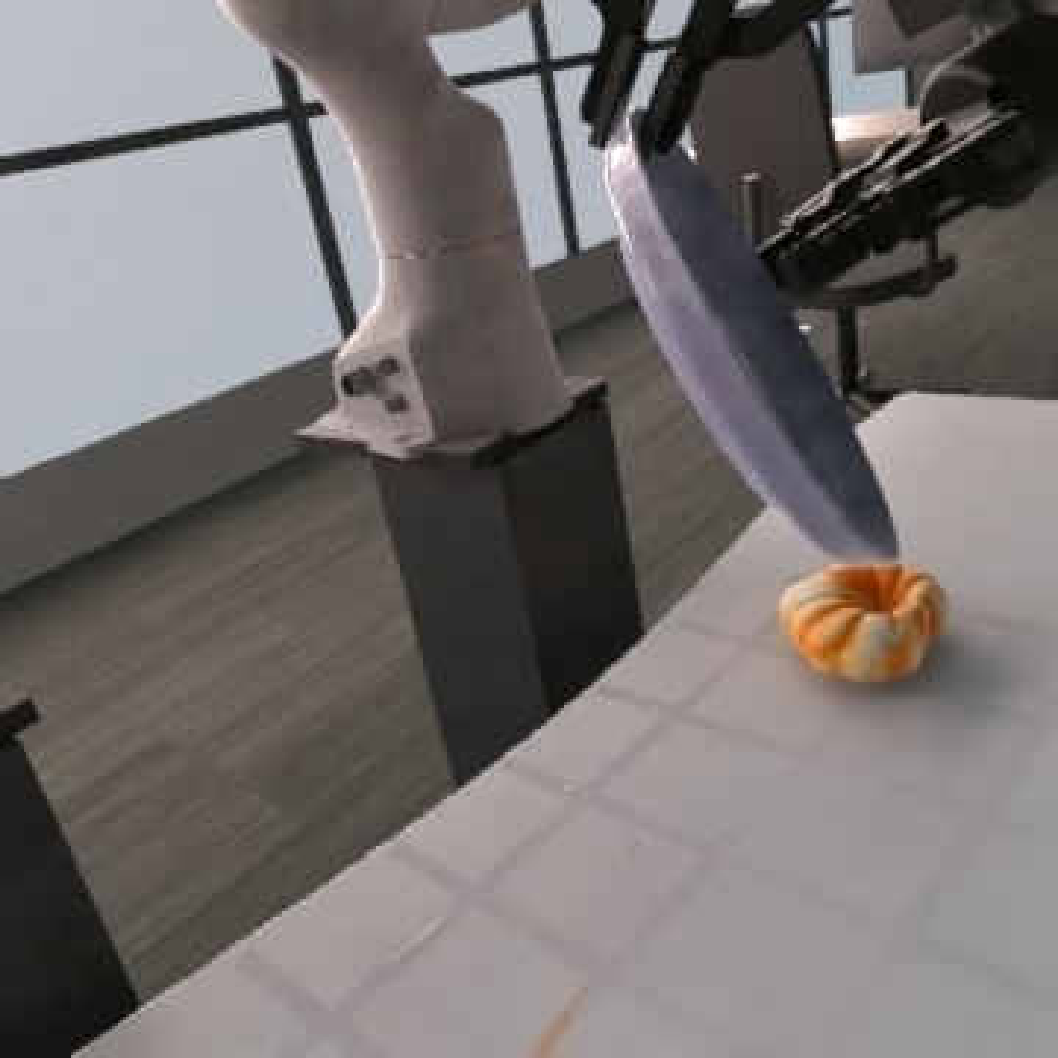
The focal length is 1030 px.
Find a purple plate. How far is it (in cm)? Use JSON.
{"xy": [724, 301], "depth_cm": 45.9}
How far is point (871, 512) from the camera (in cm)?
42.7
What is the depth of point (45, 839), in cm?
51.6
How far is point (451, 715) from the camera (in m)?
0.917
